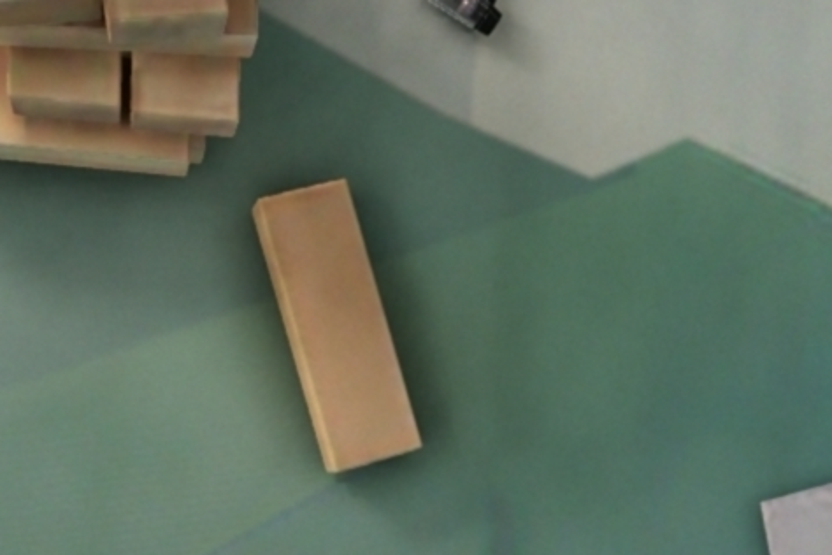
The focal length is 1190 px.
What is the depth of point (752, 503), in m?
0.363
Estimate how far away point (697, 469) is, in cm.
35.9
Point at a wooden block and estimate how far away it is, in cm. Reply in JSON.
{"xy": [337, 334], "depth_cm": 31.6}
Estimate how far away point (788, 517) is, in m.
0.362
